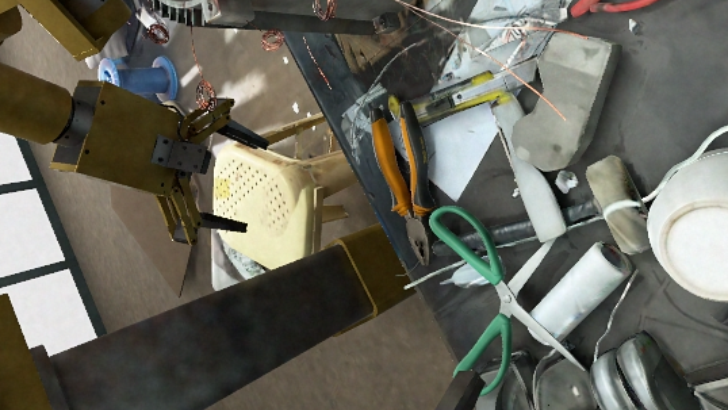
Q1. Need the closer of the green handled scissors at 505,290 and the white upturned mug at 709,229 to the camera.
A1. The white upturned mug.

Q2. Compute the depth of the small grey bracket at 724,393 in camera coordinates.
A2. 406 mm.

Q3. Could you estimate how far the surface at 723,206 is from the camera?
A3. 303 mm.

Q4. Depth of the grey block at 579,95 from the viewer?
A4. 421 mm.

